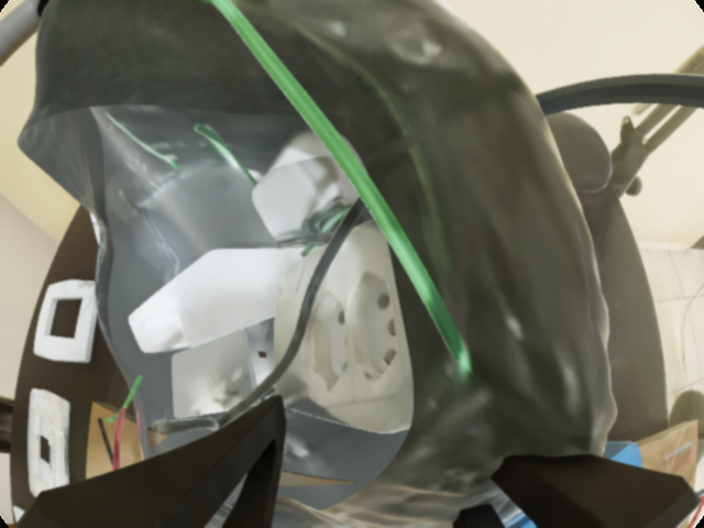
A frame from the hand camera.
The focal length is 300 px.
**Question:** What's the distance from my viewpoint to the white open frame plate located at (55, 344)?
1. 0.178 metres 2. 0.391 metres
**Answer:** 1. 0.178 metres

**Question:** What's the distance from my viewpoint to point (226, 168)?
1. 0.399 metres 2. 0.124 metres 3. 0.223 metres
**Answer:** 2. 0.124 metres

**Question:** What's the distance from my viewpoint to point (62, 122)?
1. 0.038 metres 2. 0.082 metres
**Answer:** 2. 0.082 metres

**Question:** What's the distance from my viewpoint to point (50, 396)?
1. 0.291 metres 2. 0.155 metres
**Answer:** 2. 0.155 metres

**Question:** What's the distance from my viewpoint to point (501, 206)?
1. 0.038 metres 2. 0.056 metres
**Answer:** 1. 0.038 metres

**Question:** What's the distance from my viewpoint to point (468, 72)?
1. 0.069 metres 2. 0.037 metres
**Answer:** 2. 0.037 metres

